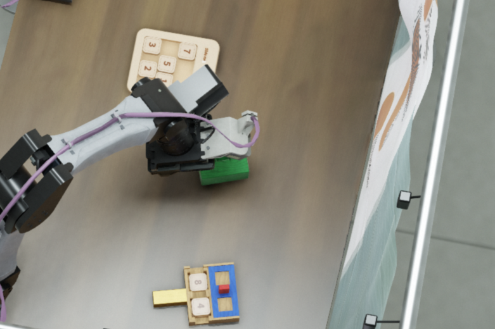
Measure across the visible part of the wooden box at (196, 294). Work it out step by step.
Real span ≈ 13.1 cm
Edges: (152, 299), (237, 291)
Span in pixels = √((237 − 152)² + (299 − 291)²) = 85 px
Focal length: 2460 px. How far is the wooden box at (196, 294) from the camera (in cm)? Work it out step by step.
Distance = focal length × real span / span in pixels = 2460 × 13.1 / 85 = 379.1 cm
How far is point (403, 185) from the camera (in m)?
2.968
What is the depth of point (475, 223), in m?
4.637
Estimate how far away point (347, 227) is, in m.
3.858
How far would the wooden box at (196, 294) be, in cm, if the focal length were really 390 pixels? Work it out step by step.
Distance = focal length × real span / span in pixels = 390 × 13.1 / 85 = 60.1 cm
